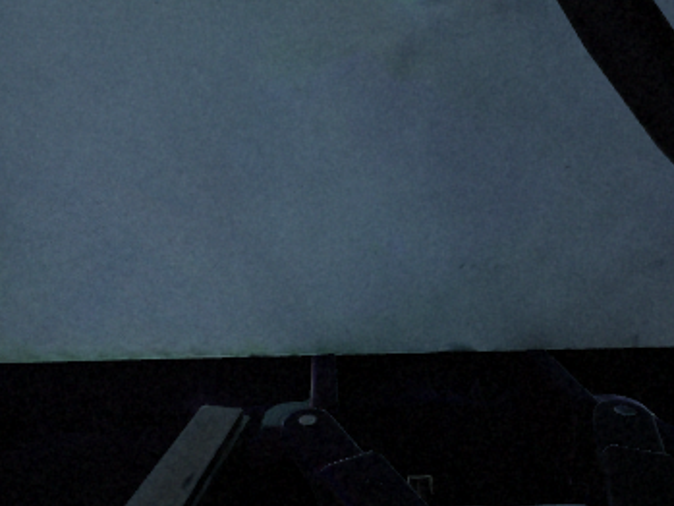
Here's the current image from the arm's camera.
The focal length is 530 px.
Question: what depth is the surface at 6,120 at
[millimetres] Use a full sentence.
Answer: The distance between the camera and the surface at 6,120 comes out to 139 mm.

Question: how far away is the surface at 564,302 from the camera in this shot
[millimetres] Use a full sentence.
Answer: The surface at 564,302 has a depth from the camera of 155 mm.

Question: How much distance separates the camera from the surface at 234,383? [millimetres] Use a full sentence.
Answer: Along the camera's viewing axis, the surface at 234,383 is 163 mm out.

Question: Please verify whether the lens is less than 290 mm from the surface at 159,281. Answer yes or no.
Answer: yes

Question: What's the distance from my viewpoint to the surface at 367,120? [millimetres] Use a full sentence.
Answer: The surface at 367,120 has a depth from the camera of 142 mm.

